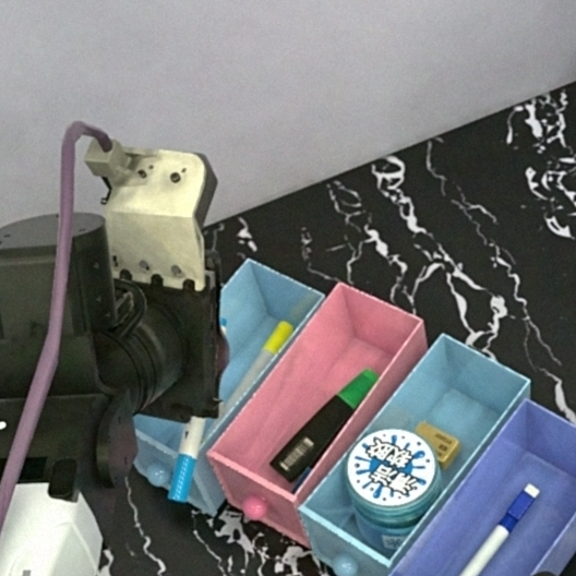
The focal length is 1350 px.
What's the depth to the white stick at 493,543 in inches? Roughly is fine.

37

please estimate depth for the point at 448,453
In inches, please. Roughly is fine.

38

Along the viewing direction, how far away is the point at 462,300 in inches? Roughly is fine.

42

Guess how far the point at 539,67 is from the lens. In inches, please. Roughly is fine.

46

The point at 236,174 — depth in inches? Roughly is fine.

45

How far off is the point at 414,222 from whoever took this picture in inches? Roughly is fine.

44

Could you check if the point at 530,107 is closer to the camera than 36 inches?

no

